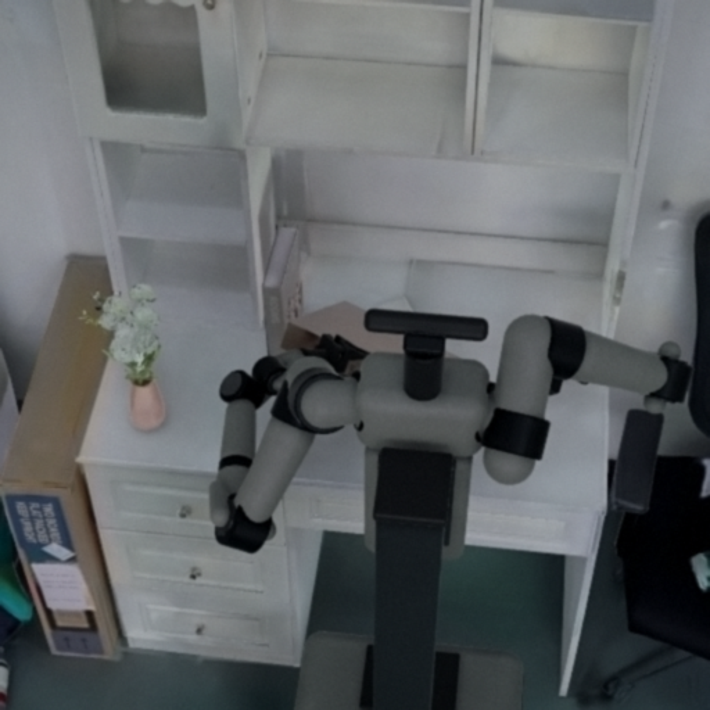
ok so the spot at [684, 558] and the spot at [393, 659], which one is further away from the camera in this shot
The spot at [684, 558]

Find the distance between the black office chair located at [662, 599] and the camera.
3.0 m

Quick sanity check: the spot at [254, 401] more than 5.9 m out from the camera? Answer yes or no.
No

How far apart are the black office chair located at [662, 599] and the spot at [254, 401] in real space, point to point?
1.0 m

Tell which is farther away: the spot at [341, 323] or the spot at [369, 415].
The spot at [341, 323]

